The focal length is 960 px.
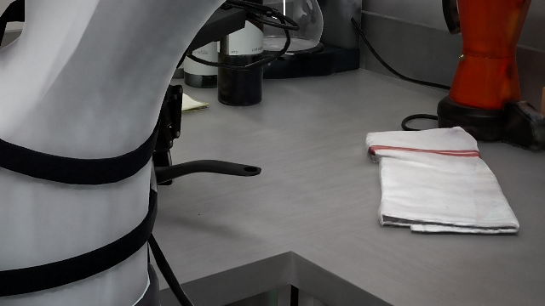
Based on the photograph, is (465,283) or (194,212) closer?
(465,283)

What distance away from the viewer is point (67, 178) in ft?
1.227

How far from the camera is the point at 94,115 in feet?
1.220

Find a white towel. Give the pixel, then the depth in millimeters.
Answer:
(461, 191), 1166 millimeters

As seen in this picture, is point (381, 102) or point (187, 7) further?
point (381, 102)

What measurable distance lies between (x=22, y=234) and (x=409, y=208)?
77.1 centimetres

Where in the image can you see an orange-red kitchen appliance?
(484, 43)

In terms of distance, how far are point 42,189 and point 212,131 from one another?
1.048m

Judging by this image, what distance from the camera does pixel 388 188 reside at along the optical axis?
46.26 inches

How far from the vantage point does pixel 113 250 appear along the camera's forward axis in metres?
0.399

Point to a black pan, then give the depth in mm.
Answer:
(226, 167), 973 mm

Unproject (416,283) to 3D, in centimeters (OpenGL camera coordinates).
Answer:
(14.2, -12.9, -94.9)

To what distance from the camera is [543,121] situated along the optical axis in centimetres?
135.6

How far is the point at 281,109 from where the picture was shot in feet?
5.058

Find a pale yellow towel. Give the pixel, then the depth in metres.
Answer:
(192, 105), 1.522 metres

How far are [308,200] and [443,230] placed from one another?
0.177 meters

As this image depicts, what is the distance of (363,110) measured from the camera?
1.547 meters

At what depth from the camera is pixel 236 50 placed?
1.517 metres

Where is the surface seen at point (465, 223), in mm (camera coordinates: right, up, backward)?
(213, -78, -1065)

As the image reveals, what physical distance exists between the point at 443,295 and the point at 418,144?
43.0 centimetres

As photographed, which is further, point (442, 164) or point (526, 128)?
point (526, 128)
